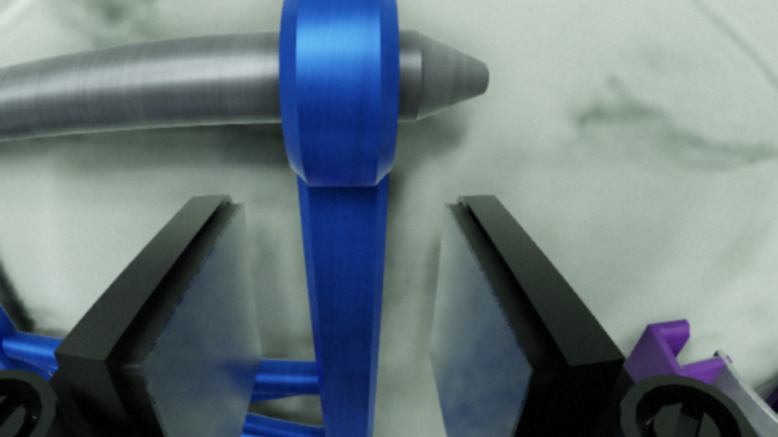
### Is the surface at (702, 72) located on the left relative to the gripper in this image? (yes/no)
no

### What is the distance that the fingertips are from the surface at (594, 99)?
approximately 54 mm

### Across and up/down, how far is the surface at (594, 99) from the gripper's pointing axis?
right: 44 mm / up: 30 mm

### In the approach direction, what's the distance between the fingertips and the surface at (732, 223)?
approximately 15 mm

